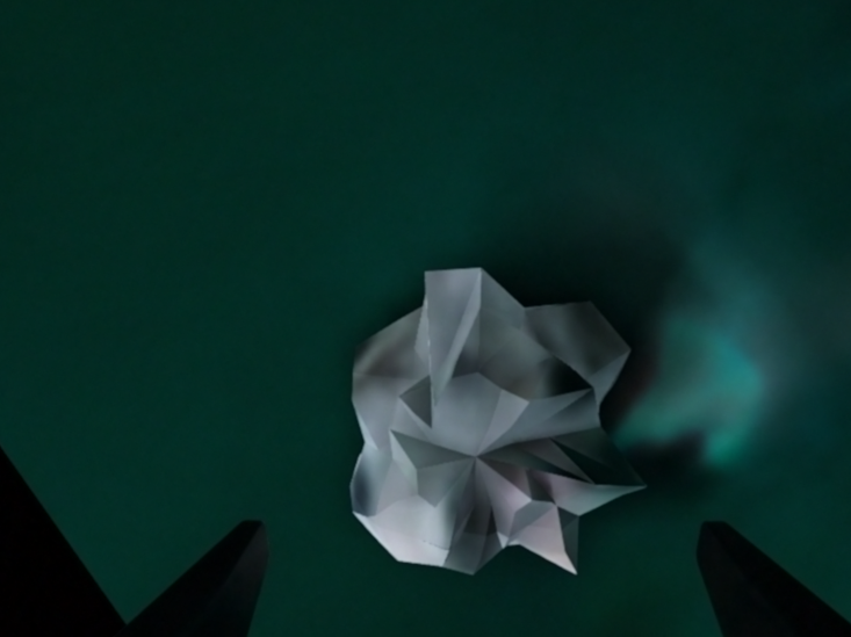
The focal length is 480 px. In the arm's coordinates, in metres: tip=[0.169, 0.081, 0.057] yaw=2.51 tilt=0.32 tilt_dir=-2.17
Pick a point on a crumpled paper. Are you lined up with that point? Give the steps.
Crumpled paper: pixel (455, 428)
Spot straight below the gripper: (480, 492)
Error right in the picture: about -0.006 m
Error up in the picture: about 0.017 m
Picture right, in the arm's axes = (cos(yaw), sin(yaw)) = (cos(2.51), sin(2.51)) = (-0.807, 0.590)
Picture up, in the arm's axes = (-sin(yaw), cos(yaw)) = (-0.590, -0.807)
Move = error right * picture right + error up * picture up = -0.006 * (-0.807, 0.590) + 0.017 * (-0.590, -0.807) = (-0.005, -0.017) m
Goal = tip + move = (0.169, 0.081) + (-0.005, -0.017) = (0.164, 0.064) m
Length of the move = sqrt((-0.005)^2 + (-0.017)^2) = 0.018 m
Lined up (within 0.02 m)? 0.018 < 0.02, so yes
